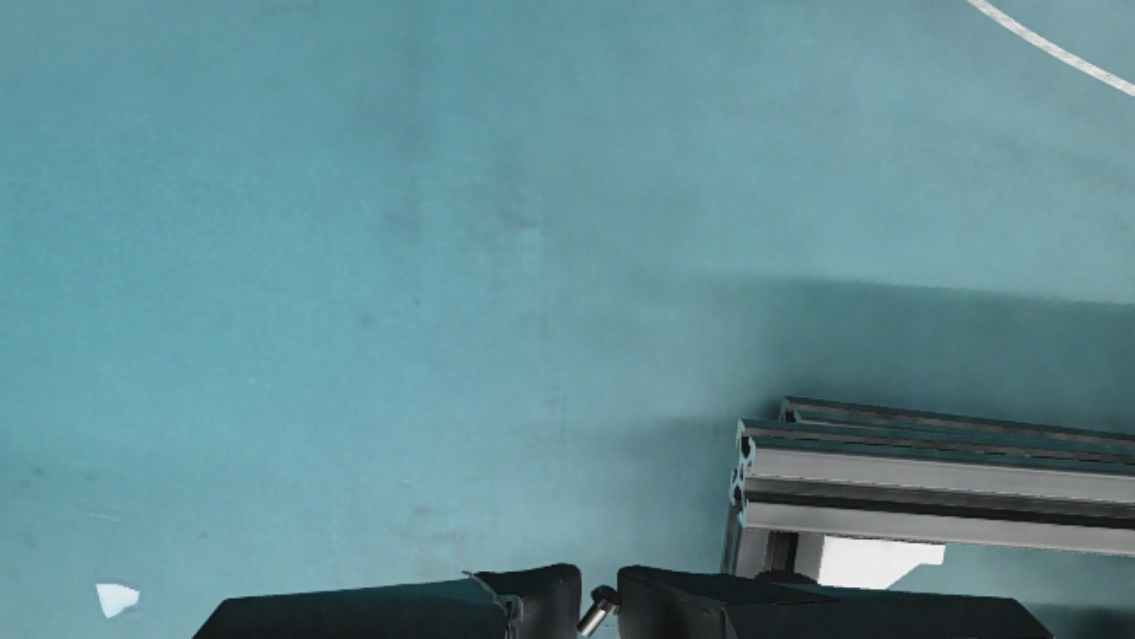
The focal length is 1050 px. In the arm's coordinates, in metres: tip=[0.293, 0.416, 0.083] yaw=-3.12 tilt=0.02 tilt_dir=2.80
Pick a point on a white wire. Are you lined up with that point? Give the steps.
White wire: pixel (1031, 36)
Going straight down, the gripper lands at: (577, 382)
Error right in the picture ≈ 0.088 m
Error up in the picture ≈ 0.082 m
Picture right, in the arm's axes = (cos(yaw), sin(yaw)) = (cos(-3.12), sin(-3.12)) = (-1.000, -0.022)
Picture up, in the arm's axes = (-sin(yaw), cos(yaw)) = (0.022, -1.000)
Move = error right × picture right + error up × picture up = 0.088 × (-1.000, -0.022) + 0.082 × (0.022, -1.000) = (-0.086, -0.084) m
Target = tip + move = (0.293, 0.416) + (-0.086, -0.084) = (0.207, 0.332) m
Distance to move = √((-0.086)² + (-0.084)²) = 0.120 m
Lined up (within 0.02 m)? 0.120 ≥ 0.02, so no
